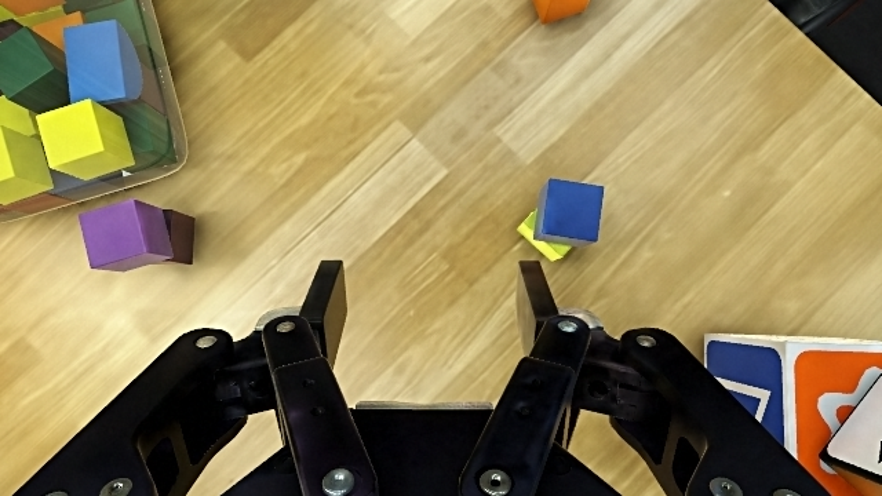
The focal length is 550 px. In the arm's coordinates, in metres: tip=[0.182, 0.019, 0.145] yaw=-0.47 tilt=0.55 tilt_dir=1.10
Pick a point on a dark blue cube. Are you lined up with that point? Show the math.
Dark blue cube: pixel (575, 221)
Spot straight below the gripper: (434, 288)
Offset right in the picture ≈ 0.062 m
Offset up in the picture ≈ 0.028 m
Picture right, in the arm's axes = (cos(yaw), sin(yaw)) = (cos(-0.47), sin(-0.47)) = (0.892, -0.453)
Picture up, in the arm's axes = (-sin(yaw), cos(yaw)) = (0.453, 0.892)
Move = offset right · picture right + offset up · picture up = 0.062 · (0.892, -0.453) + 0.028 · (0.453, 0.892) = (0.068, -0.003) m
New position = tip + move = (0.182, 0.019) + (0.068, -0.003) = (0.250, 0.016) m
Distance to move = √(0.068² + (-0.003)²) = 0.068 m
Lined up (within 0.02 m)? 0.068 ≥ 0.02, so no
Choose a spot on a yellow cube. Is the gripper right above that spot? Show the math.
Yellow cube: pixel (527, 226)
Spot straight below the gripper: (434, 288)
Offset right in the picture ≈ 0.045 m
Offset up in the picture ≈ 0.029 m
Picture right, in the arm's axes = (cos(yaw), sin(yaw)) = (cos(-0.47), sin(-0.47)) = (0.892, -0.453)
Picture up, in the arm's axes = (-sin(yaw), cos(yaw)) = (0.453, 0.892)
Move = offset right · picture right + offset up · picture up = 0.045 · (0.892, -0.453) + 0.029 · (0.453, 0.892) = (0.053, 0.005) m
New position = tip + move = (0.182, 0.019) + (0.053, 0.005) = (0.235, 0.024) m
Distance to move = √(0.053² + 0.005²) = 0.053 m
Lined up (within 0.02 m)? 0.053 ≥ 0.02, so no
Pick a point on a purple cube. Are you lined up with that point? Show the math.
Purple cube: pixel (106, 233)
Spot straight below the gripper: (434, 288)
Offset right in the picture ≈ -0.144 m
Offset up in the picture ≈ 0.023 m
Picture right, in the arm's axes = (cos(yaw), sin(yaw)) = (cos(-0.47), sin(-0.47)) = (0.892, -0.453)
Picture up, in the arm's axes = (-sin(yaw), cos(yaw)) = (0.453, 0.892)
Move = offset right · picture right + offset up · picture up = -0.144 · (0.892, -0.453) + 0.023 · (0.453, 0.892) = (-0.118, 0.086) m
New position = tip + move = (0.182, 0.019) + (-0.118, 0.086) = (0.064, 0.105) m
Distance to move = √((-0.118)² + 0.086²) = 0.146 m
Lined up (within 0.02 m)? 0.146 ≥ 0.02, so no
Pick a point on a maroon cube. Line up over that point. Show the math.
Maroon cube: pixel (183, 234)
Spot straight below the gripper: (434, 288)
Offset right in the picture ≈ -0.128 m
Offset up in the picture ≈ 0.027 m
Picture right, in the arm's axes = (cos(yaw), sin(yaw)) = (cos(-0.47), sin(-0.47)) = (0.892, -0.453)
Picture up, in the arm's axes = (-sin(yaw), cos(yaw)) = (0.453, 0.892)
Move = offset right · picture right + offset up · picture up = -0.128 · (0.892, -0.453) + 0.027 · (0.453, 0.892) = (-0.102, 0.082) m
New position = tip + move = (0.182, 0.019) + (-0.102, 0.082) = (0.080, 0.101) m
Distance to move = √((-0.102)² + 0.082²) = 0.131 m
Lined up already (within 0.02 m)? 0.131 ≥ 0.02, so no
